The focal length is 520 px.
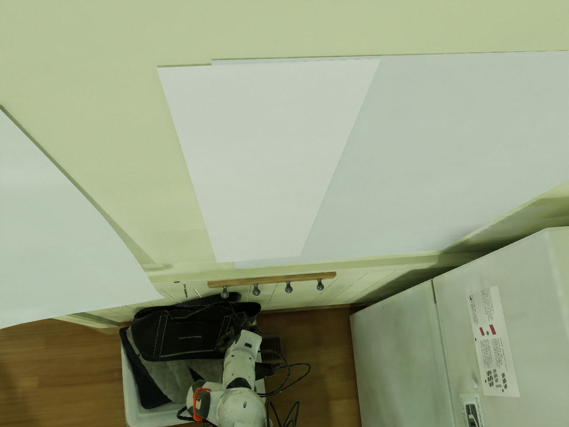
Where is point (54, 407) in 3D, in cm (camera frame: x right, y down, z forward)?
(-99.1, 83.5, 224.6)

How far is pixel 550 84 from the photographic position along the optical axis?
0.458 m

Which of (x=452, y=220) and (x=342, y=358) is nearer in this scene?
(x=452, y=220)

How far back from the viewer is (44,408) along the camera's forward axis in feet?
7.356

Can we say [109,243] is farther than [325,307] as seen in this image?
No

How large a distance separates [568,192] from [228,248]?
22.45 inches

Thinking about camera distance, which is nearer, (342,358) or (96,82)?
(96,82)

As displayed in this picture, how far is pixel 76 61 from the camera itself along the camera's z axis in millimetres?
365

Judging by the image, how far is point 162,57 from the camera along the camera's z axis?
36.9 cm

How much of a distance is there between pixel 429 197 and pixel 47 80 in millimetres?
552

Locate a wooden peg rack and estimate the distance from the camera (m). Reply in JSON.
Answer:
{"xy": [269, 280], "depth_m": 1.280}

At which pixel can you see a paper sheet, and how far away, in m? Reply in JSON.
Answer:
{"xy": [278, 119], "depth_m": 0.473}

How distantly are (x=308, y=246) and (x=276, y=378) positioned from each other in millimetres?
1486

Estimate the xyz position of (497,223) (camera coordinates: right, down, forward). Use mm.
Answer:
(410, 19, 1003)

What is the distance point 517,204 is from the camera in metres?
0.863

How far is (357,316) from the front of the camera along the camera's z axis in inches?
87.43

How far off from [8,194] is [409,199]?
1.732 ft

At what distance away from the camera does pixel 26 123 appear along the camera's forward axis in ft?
1.464

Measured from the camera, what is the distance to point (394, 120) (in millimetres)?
501
